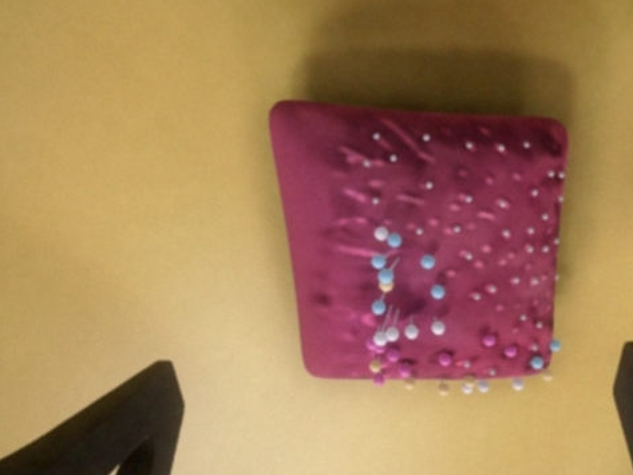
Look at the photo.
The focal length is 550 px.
- Range to the crimson pincushion located at 447,214, in centimetres? Answer in JSON.
- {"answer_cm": 14.7}
- Calculate the distance from the crimson pincushion located at 447,214 to the spot at 304,253. In centimetres, please. Answer in JSON.
- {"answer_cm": 4.5}
- Determine whether the spot at 501,460 or the spot at 304,253 is closer to the camera. Answer in JSON.
- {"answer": "spot at 304,253"}
- I need to know which is nearer the camera, the spot at 609,0 or the spot at 75,220. Answer in JSON.
- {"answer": "spot at 609,0"}
- From where this photo was taken, how far away is the spot at 122,236, in centimetres? Answer in JSON.
- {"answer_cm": 20.3}
- From the viewpoint of this shot, is the spot at 459,435 under 10 centimetres away? Answer in JSON.
- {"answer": false}
- The spot at 374,418 is less than 35 centimetres from camera, true? Answer in JSON.
- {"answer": true}
